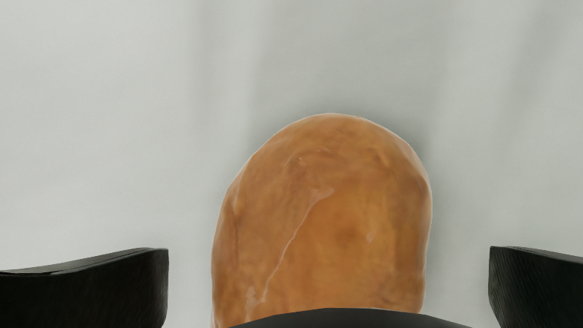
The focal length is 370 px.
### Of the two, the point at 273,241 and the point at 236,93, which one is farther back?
point at 236,93

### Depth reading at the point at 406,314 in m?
0.030

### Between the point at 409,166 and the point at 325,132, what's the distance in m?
0.023

